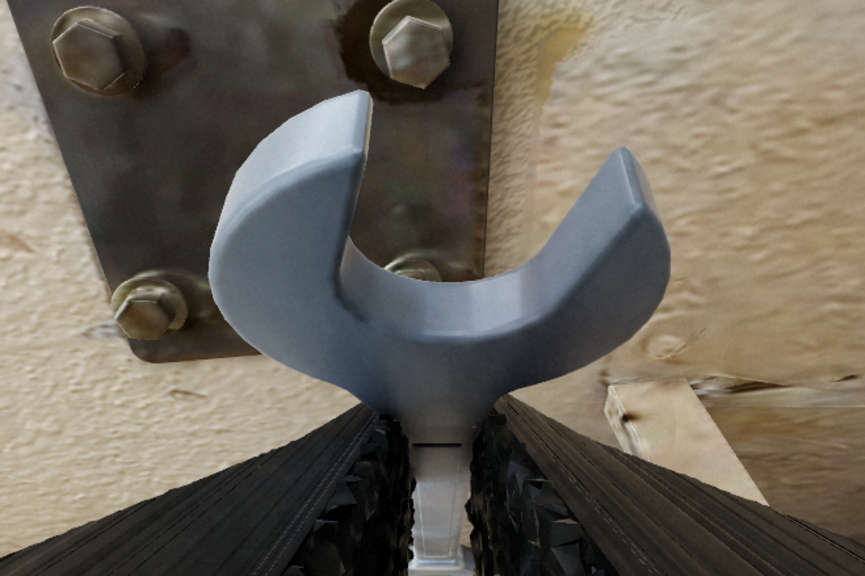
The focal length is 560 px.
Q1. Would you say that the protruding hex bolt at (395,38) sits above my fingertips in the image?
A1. Yes.

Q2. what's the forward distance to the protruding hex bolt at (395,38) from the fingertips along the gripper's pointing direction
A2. Approx. 0.047 meters.

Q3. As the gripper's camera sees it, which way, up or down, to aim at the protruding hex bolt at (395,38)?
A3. The gripper should go up.

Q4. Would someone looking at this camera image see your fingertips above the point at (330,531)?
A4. Yes.

